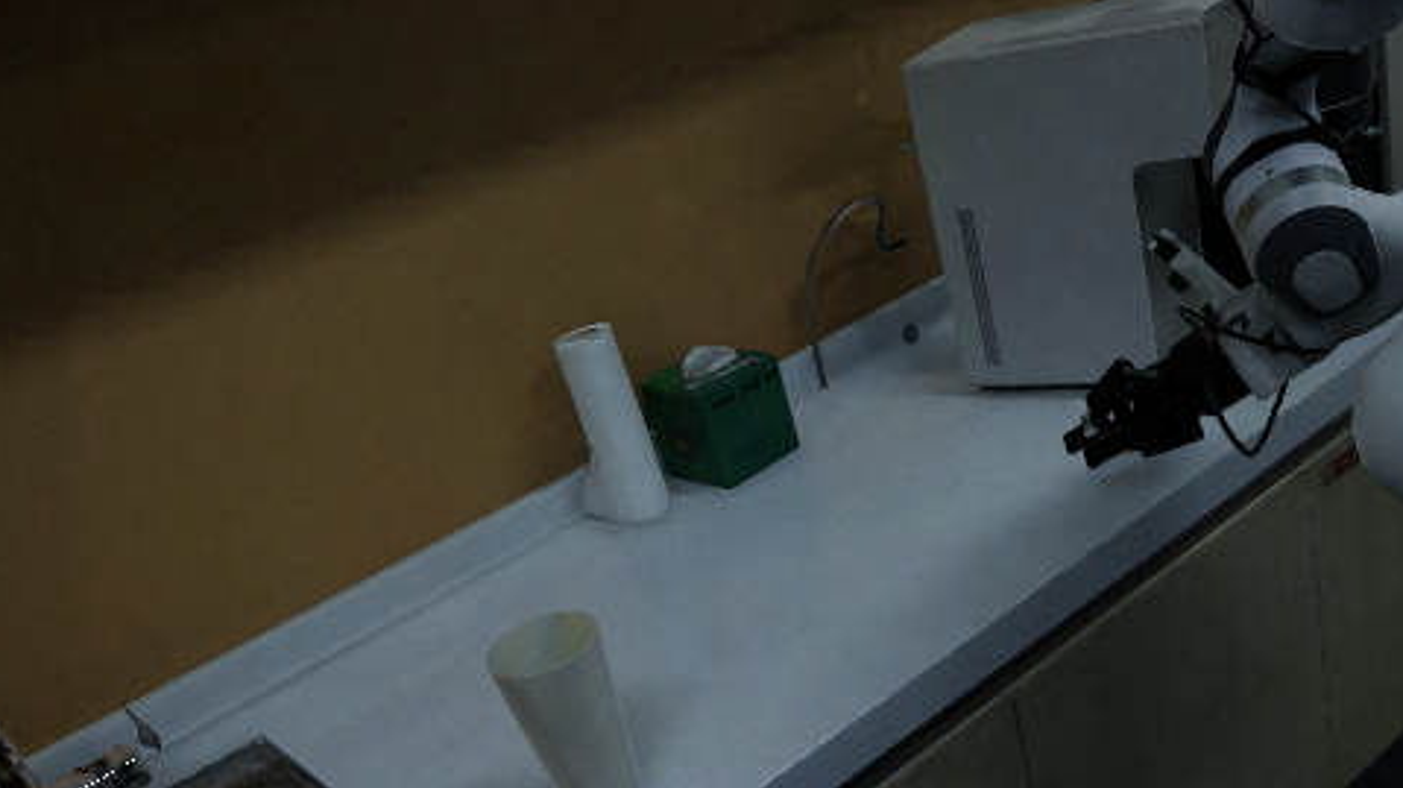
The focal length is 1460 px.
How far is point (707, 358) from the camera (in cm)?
161.6
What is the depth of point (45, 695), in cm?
135.1
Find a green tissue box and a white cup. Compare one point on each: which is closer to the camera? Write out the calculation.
Green tissue box: at (736, 399), depth ≈ 161.0 cm
White cup: at (575, 730), depth ≈ 107.7 cm
Depths: 107.7 < 161.0
Answer: white cup
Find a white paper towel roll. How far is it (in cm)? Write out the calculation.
Pixel: (637, 481)
Edge pixels: (569, 334), (634, 527)
Span in the image = √((634 − 569)² + (527 − 334)²) = 204 px
Actual span ≈ 22.0 cm
Distance = focal length × actual span ÷ span in the image = 1460 × 22.0 ÷ 204 = 157.5 cm
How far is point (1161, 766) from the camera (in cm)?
150.3
